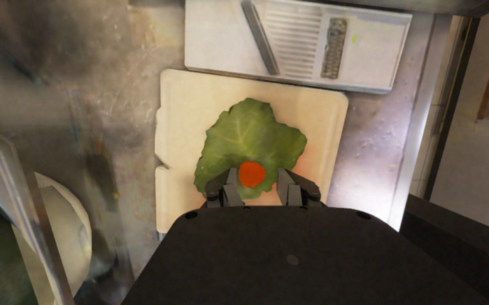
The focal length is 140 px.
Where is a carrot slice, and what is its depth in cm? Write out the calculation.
Location: (249, 169)
Endpoints: (238, 174), (265, 174)
Span in pixels = 265 - 238 = 27 px
Physical span ≈ 3.1 cm
Depth = focal length · physical span / span in pixels = 140 · 3.1 / 27 = 16.1 cm
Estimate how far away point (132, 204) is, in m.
0.188
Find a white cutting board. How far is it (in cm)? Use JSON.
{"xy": [186, 101], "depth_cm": 15.6}
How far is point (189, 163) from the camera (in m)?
0.169
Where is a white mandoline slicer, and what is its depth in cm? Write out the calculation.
Location: (220, 29)
Endpoints: (184, 29), (401, 54)
Span in pixels = √((401 - 184)² + (54 - 29)²) = 218 px
Physical span ≈ 22.0 cm
Depth = focal length · physical span / span in pixels = 140 · 22.0 / 218 = 14.1 cm
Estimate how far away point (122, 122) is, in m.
0.168
